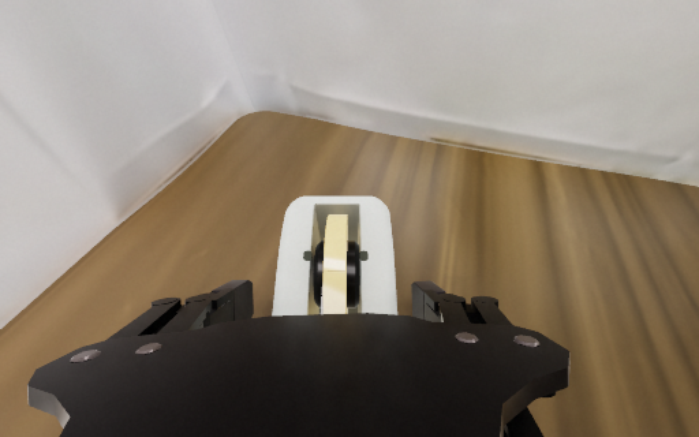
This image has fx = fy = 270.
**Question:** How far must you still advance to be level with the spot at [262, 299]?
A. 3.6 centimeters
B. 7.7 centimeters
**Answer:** A

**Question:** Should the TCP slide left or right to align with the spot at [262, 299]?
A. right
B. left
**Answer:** B

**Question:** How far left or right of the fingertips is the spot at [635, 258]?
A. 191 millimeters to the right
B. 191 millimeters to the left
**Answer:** A

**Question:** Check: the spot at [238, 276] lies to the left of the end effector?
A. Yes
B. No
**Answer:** A

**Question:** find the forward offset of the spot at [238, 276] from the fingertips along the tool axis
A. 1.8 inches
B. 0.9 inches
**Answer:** A

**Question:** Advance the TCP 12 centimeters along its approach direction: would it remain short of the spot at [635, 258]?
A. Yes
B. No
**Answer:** B

